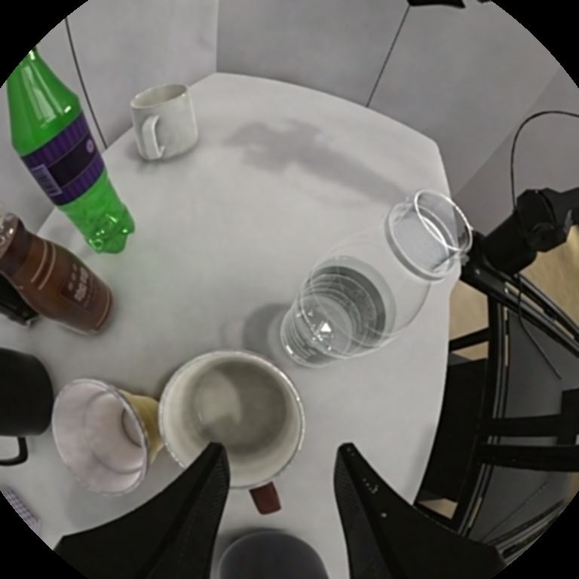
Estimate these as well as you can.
The forward offset of the clear water bottle at <334, 301> from the gripper's fingertips along the approach axis is 0.028 m.
Relative to the end effector, the yellow cup falls on the left.
Measured sideways from the fingers, the position of the red mug at <215, 406> is 0.059 m to the left.
